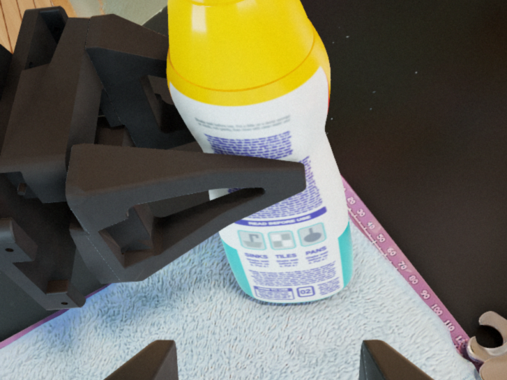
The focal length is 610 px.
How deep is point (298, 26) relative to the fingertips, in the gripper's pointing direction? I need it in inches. Approximately 4.3 inches.
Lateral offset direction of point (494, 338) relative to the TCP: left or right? Right.
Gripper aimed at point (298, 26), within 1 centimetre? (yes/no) No.
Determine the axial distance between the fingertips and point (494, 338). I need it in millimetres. Approximately 191 millimetres.
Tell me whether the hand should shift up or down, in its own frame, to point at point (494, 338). Down.
